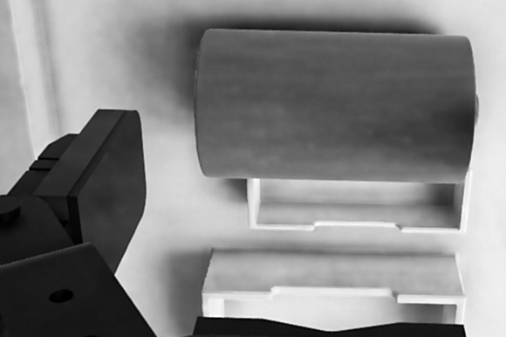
Prompt: What is the full left/right, up/down, forward/back move of the jaws toward the thick grey cylinder @ (373, 125)? I need it in inches. Answer in JSON. Use signs: + is right and up and forward.
Response: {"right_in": 0.3, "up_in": 0.1, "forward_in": 0.4}

Prompt: If the gripper were to line up with pixel (258, 203), would it shift left or right? Answer in JSON.
Response: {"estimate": "left"}

Prompt: Homework: in the wrist camera image, how far above or below the gripper axis is pixel (258, 203)? I need it in inches. Answer in JSON. Use signs: + is up.
Response: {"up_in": -1.2}

Prompt: How far does the arm still need to advance before the fingertips are even with pixel (258, 203)? I need it in inches. Answer in JSON.
Response: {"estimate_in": 1.5}

